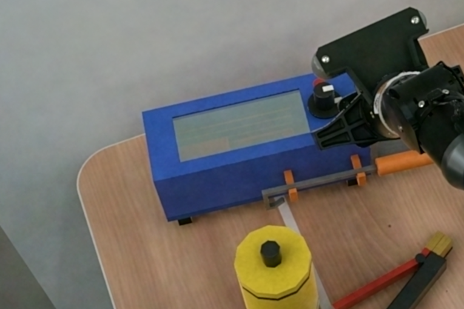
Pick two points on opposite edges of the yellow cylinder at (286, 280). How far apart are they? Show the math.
Physical size ≈ 7.8 cm
Edges: (242, 293), (314, 272)
Size in the image = √((314 − 242)² + (293 − 272)²) = 75 px
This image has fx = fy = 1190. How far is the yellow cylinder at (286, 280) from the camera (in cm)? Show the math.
Depth = focal length × physical size / size in the image = 1190 × 7.8 / 75 = 123.8 cm
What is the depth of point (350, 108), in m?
1.179
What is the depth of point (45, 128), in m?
1.415
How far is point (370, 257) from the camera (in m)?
1.362
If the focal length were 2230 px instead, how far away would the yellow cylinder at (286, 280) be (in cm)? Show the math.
Depth = focal length × physical size / size in the image = 2230 × 7.8 / 75 = 231.9 cm
